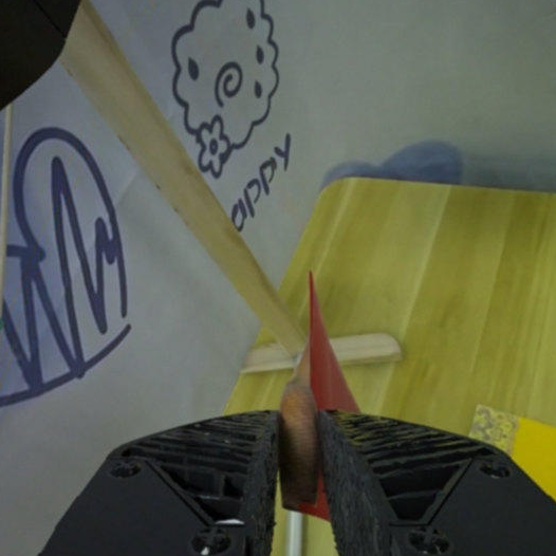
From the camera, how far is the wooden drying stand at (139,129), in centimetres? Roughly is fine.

About 29 centimetres.

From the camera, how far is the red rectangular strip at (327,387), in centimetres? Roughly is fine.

About 18 centimetres.

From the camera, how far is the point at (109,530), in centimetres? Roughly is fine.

About 6 centimetres.

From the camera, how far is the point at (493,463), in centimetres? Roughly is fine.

About 8 centimetres.

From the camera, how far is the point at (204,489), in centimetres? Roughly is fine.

About 8 centimetres.

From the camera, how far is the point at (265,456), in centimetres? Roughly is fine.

About 8 centimetres.

